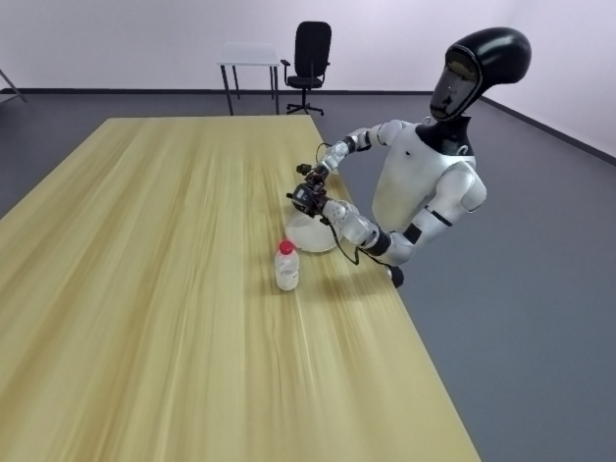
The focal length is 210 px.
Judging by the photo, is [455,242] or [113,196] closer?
[113,196]

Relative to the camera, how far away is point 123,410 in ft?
1.32

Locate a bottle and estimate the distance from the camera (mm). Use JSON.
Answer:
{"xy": [287, 273], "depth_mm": 505}

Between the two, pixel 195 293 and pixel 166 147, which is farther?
pixel 166 147

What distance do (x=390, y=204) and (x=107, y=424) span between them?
77.9cm

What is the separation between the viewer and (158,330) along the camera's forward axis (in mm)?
497

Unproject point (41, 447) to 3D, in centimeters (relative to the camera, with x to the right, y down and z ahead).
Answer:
(-46.1, 37.5, 36.6)

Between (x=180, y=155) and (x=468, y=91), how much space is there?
43.10 inches

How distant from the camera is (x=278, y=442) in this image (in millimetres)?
385

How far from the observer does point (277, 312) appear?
21.21 inches

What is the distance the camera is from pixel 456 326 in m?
1.32

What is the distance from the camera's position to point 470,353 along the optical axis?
1219mm

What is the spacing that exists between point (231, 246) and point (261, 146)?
0.65 metres

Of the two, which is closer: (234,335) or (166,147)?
(234,335)

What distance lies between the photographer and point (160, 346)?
475mm

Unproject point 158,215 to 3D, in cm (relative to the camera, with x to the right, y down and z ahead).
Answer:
(-52.5, -5.6, 73.7)

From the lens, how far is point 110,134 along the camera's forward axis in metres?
1.09

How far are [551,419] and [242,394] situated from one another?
1587mm
